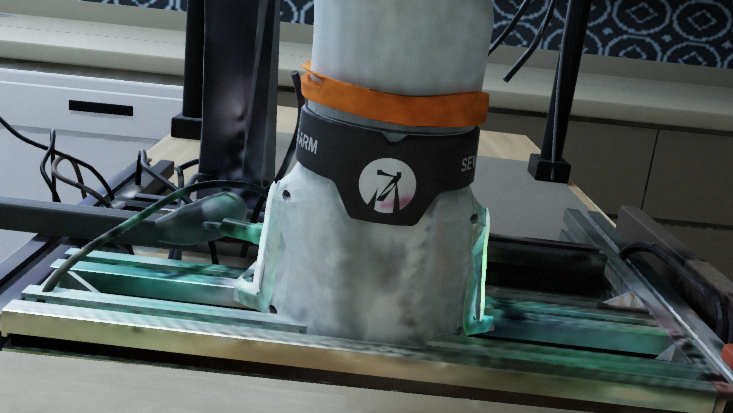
- Judging by depth only, is the spot at (438, 351) nearer to the viewer than the spot at (610, 123)? (yes/no)
- Yes.
- Which has the larger distance to the camera, the spot at (63, 250) or the spot at (348, 388)?
- The spot at (63, 250).
- Estimate depth: the spot at (307, 410). A rough figure will do.
- Approximately 35 cm.
- what is distance of the spot at (347, 323) to the camera
A rough figure will do.
- Approximately 45 cm.
- Can you tell how far the spot at (105, 196) is from the camera? A rough figure will do.
- Approximately 66 cm.
